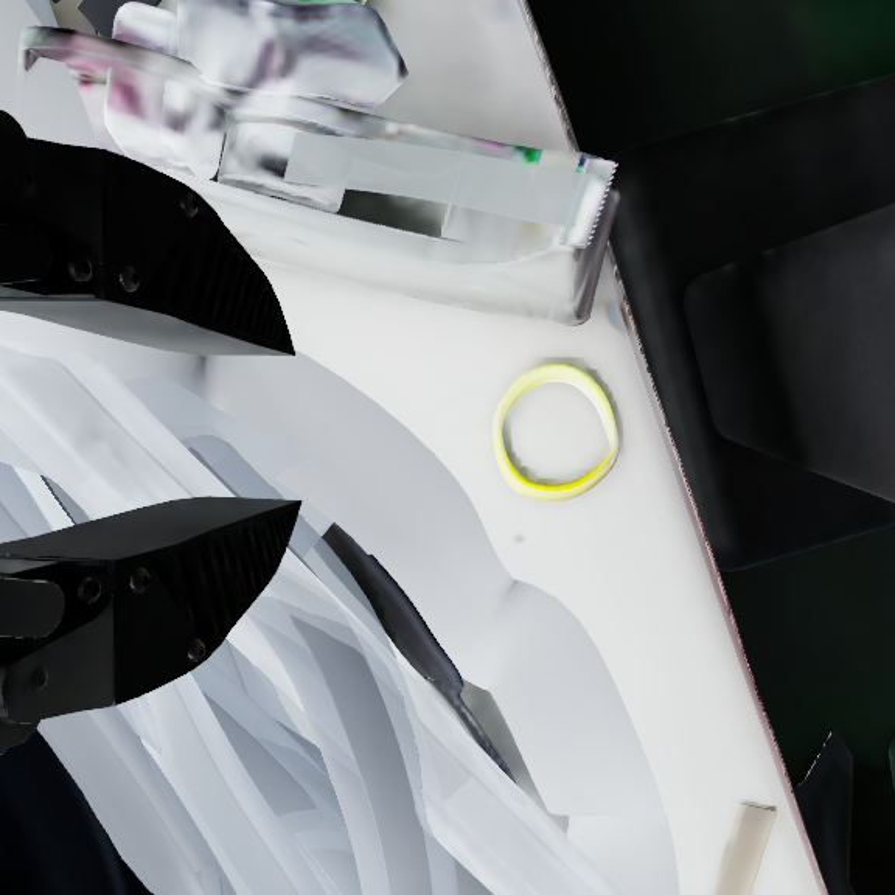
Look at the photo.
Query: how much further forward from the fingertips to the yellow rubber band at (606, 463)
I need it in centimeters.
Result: 20.3
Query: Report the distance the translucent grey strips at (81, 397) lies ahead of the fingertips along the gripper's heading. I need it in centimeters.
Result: 9.3
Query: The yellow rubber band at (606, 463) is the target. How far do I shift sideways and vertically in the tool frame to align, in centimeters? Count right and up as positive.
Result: (6.8, -1.8)
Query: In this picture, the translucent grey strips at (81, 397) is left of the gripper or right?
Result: left
